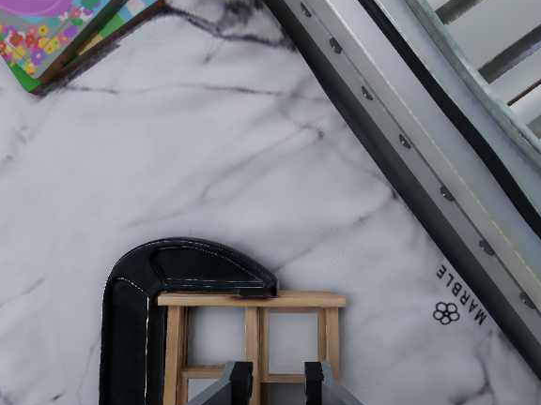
| the puzzle board at (x=125, y=17) left or right of hand | left |
| gripper-frame offset to the point at (x=30, y=79) | 218 mm left, 208 mm up and 61 mm forward |
| the point at (x=40, y=68) offset left or right of the gripper | 201 mm left |
| the puzzle board at (x=125, y=17) above/below tool axis (wrist cam) | 261 mm up |
| forward distance from the jaw tips along the gripper's pointing direction to the puzzle board at (x=125, y=17) | 60 mm |
| remaining end effector advance to the point at (x=40, y=68) | 53 mm |
